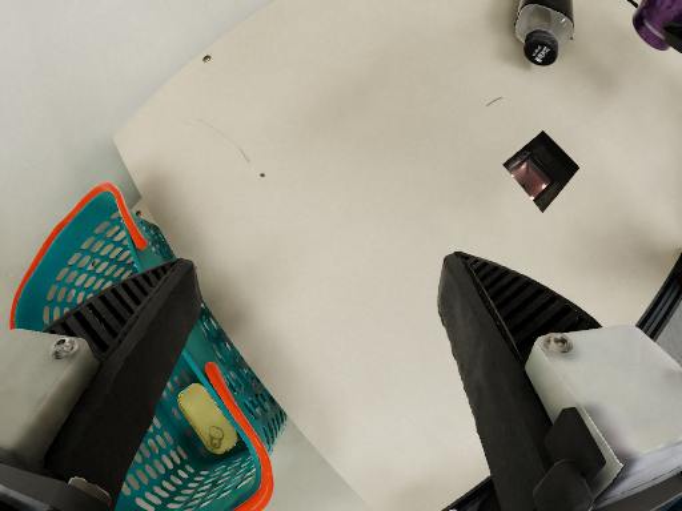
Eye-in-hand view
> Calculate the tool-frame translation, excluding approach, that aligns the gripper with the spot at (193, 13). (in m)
left: 0.179, up: 0.187
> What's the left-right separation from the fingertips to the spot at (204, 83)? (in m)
left: 0.169
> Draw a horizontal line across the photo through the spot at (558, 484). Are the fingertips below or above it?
above
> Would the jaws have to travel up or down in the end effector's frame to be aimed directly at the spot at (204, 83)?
up
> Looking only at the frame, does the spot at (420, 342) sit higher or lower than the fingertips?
lower
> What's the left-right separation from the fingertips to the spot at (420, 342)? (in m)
right: 0.077
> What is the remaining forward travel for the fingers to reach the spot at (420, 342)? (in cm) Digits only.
12.7
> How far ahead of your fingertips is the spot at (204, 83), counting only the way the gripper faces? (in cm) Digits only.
32.9
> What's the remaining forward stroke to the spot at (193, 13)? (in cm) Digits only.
32.2
